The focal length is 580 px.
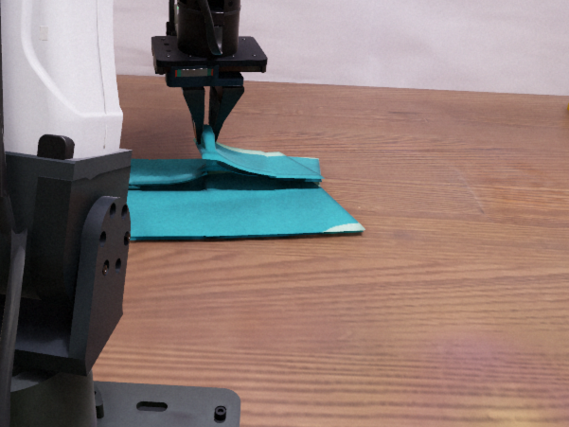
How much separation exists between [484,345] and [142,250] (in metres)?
0.28

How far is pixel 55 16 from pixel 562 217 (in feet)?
1.82

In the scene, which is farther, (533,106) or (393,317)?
(533,106)

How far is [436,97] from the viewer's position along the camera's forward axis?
3.136ft

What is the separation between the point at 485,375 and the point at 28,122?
1.089ft

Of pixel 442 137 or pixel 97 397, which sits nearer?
pixel 97 397

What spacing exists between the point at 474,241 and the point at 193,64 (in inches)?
12.13

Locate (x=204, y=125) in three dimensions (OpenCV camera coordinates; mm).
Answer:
(-81, -89, 574)

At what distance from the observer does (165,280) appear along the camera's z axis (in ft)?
1.53

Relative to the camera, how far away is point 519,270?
51.8 centimetres

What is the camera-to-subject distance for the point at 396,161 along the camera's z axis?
2.329 feet

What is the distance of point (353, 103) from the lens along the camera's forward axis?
89.9 centimetres

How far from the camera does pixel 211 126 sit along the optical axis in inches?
22.68

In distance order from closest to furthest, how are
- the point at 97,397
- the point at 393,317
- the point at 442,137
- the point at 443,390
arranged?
the point at 97,397
the point at 443,390
the point at 393,317
the point at 442,137

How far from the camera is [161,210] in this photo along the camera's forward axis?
21.48 inches

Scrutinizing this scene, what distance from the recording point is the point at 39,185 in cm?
21.0

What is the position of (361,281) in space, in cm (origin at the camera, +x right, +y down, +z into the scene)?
(6.3, 5.5, 48.6)

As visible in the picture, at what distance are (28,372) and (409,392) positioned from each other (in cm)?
24.2

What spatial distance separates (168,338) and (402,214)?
28.6cm

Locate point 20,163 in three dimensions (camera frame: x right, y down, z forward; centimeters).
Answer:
(-9.9, -1.9, 21.0)

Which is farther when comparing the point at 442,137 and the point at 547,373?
the point at 442,137

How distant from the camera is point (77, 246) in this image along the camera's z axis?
0.734ft

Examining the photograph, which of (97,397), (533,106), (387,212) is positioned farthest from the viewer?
(533,106)
